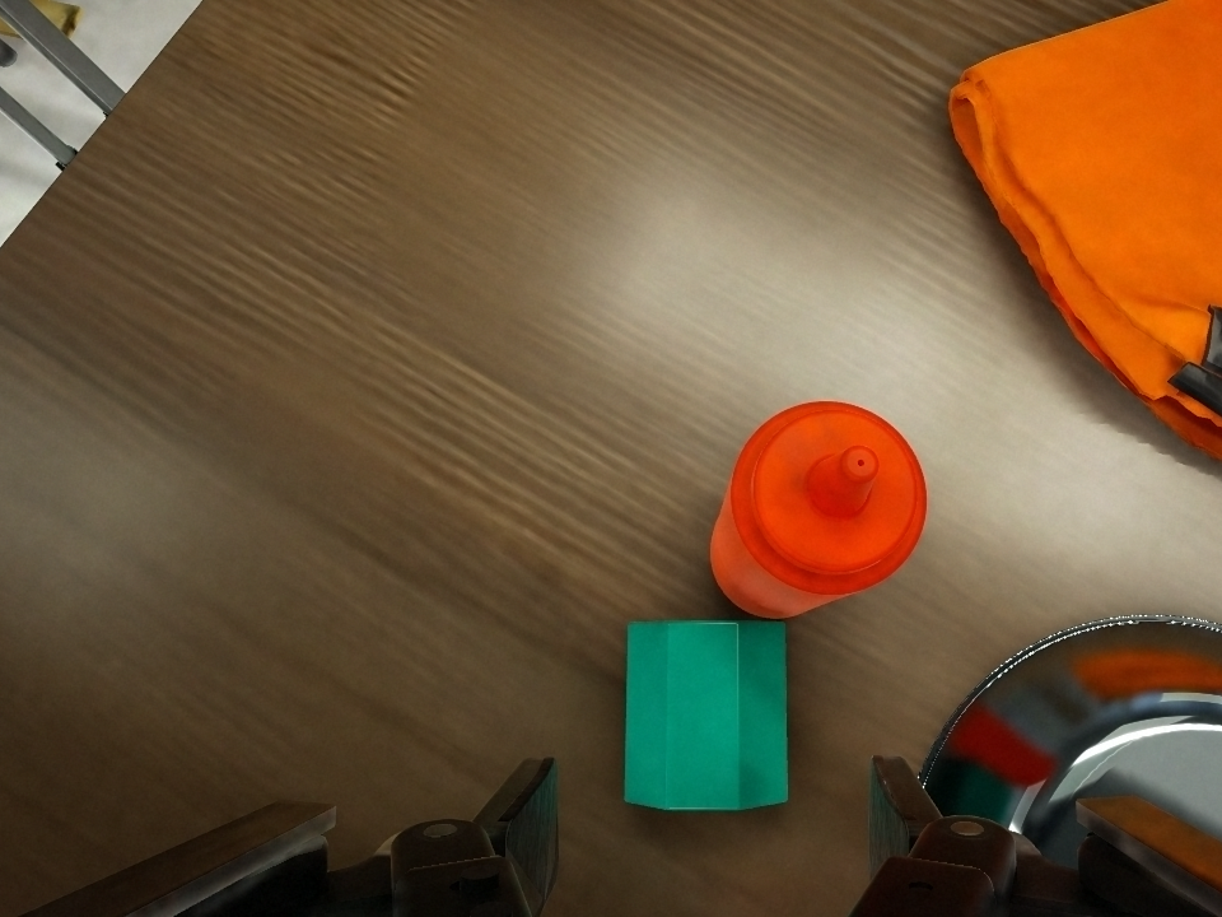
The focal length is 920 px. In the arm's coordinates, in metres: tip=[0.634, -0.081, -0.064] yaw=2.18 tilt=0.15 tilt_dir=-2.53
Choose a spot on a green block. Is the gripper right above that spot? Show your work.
Green block: at (702, 694)
Where the gripper would land: (719, 781)
Error right in the image ≈ -0.003 m
Error up in the image ≈ 0.018 m
Image right, in the arm's axes = (cos(yaw), sin(yaw)) = (cos(2.18), sin(2.18)) = (-0.572, 0.820)
Image up, in the arm's axes = (-sin(yaw), cos(yaw)) = (-0.820, -0.572)
Move = error right * image right + error up * image up = -0.003 * (-0.572, 0.820) + 0.018 * (-0.820, -0.572) = (-0.013, -0.013) m
Target = tip + move = (0.634, -0.081) + (-0.013, -0.013) = (0.621, -0.094) m
Length of the move = sqrt((-0.013)^2 + (-0.013)^2) = 0.018 m
Lined up (within 0.02 m)? 0.018 < 0.02, so yes
